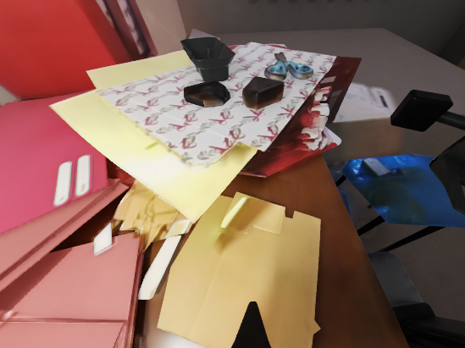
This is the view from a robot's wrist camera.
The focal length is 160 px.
(1) how to center the jaws on the light blue scissors? left or right, up or down, how much
Give it in mm.
Solution: 51 mm to the right, 211 mm up
(2) Give the end-effector-frame move to the white patterned sheet seen at (234, 124), all three parts. Give it in mm.
Solution: 18 mm to the left, 124 mm up, 63 mm forward
(3) Forward distance along the gripper's axis, fingertips to the reddish-pink paper sleeve seen at (107, 286)? Give it in mm.
Solution: 29 mm
